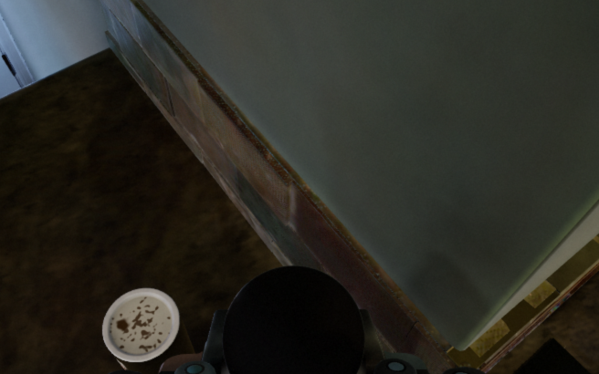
Between the spot at x=497, y=282 and the spot at x=251, y=368, what's closest to the camera? Use a full sentence.
Answer:
Of the spot at x=497, y=282 and the spot at x=251, y=368, the one in front from the camera's view is the spot at x=251, y=368.
Tell me the distance from the camera to the spot at x=549, y=129. Report lengths in m. Use a full sentence.
Answer:
In this image, the depth of the spot at x=549, y=129 is roughly 0.146 m.
Less than 0.1 m from the camera: is that where the spot at x=380, y=124 is? (yes/no)
Answer:
No
